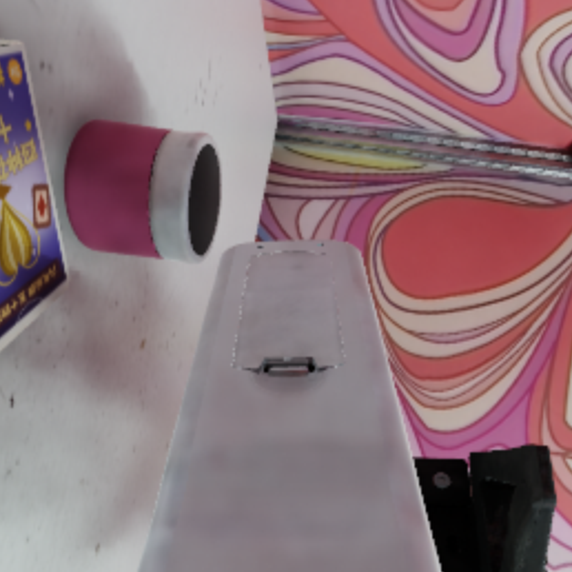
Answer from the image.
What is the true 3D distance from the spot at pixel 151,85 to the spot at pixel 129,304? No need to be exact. 0.13 m
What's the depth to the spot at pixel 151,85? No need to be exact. 0.33 m
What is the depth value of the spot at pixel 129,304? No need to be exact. 0.33 m
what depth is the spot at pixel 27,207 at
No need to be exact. 0.19 m
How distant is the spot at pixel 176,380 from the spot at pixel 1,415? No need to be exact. 0.23 m
